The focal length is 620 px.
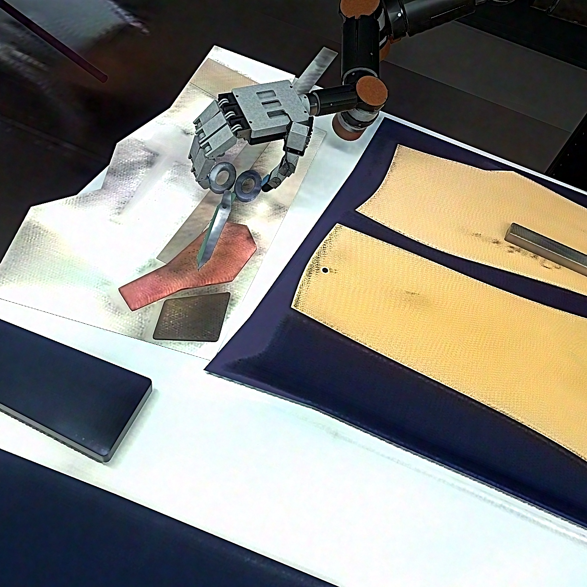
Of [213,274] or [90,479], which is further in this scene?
[213,274]

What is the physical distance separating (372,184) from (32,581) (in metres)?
0.95

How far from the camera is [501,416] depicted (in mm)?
1081

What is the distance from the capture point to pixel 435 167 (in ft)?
4.53

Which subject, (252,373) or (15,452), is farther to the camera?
(252,373)

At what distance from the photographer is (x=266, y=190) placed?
45.98 inches

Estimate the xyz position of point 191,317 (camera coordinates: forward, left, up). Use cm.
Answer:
(108.8, 17.8, -4.1)

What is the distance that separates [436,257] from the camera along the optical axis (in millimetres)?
1250

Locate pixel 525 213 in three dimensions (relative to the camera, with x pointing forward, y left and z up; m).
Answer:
(1.338, -0.500, 0.172)

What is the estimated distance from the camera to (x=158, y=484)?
0.94 metres

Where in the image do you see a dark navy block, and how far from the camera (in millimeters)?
[76, 399], 952 millimeters

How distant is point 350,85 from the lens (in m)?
1.15

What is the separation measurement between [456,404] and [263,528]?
1.296ft

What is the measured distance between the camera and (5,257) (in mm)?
1104

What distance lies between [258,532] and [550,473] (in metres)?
0.50

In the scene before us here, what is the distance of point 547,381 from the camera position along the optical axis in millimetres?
1129

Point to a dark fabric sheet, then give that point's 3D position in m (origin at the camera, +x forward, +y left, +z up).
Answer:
(419, 418), at (1.057, -0.215, -0.212)

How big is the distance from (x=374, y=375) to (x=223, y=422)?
27.6 cm
